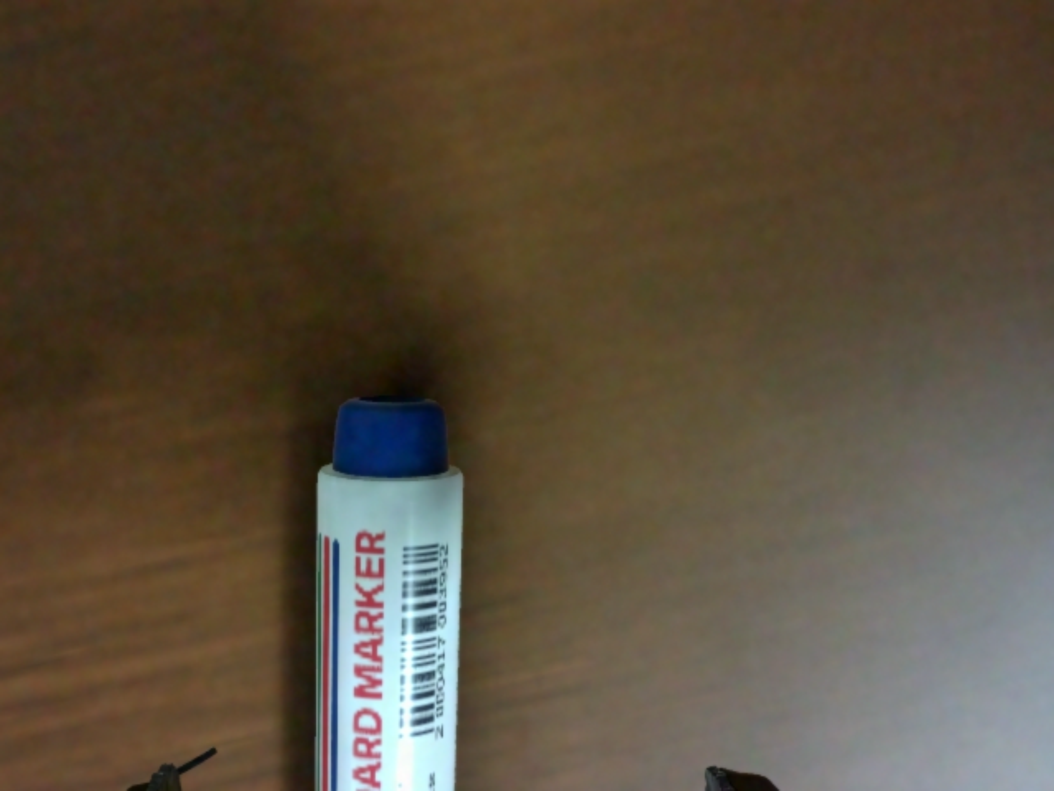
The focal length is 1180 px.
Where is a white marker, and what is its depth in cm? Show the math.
Location: (412, 575)
Opposite edges: (316, 592), (459, 594)
Size in the image = sqrt((459 - 316)**2 + (594 - 592)**2) = 143 px
Physical size ~ 1.6 cm
Distance = focal length * physical size / size in the image = 1180 * 1.6 / 143 = 13.2 cm
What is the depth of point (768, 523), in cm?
14.2
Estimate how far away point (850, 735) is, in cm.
14.5
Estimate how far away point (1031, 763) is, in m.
0.15
